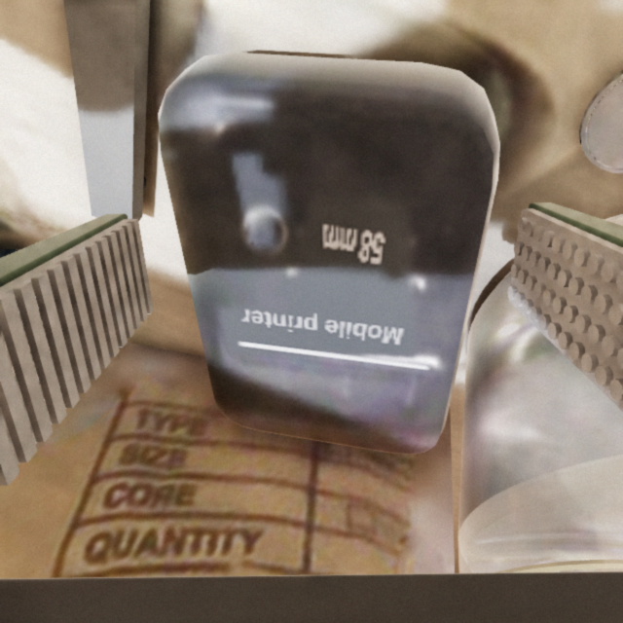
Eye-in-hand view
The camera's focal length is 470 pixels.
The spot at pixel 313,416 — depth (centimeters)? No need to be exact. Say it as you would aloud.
sixteen centimetres
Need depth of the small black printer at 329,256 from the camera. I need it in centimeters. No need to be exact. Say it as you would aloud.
eleven centimetres
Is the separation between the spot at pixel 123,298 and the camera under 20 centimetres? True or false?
true
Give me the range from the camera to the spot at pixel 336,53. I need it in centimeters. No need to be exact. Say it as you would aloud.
eleven centimetres
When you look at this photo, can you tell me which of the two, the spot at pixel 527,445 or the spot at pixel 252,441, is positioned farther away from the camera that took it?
the spot at pixel 252,441
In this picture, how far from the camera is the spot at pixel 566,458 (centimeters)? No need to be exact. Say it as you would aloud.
nine centimetres
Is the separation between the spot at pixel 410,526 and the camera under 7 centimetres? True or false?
false
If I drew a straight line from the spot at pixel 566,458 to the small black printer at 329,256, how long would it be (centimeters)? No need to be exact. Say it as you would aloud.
seven centimetres
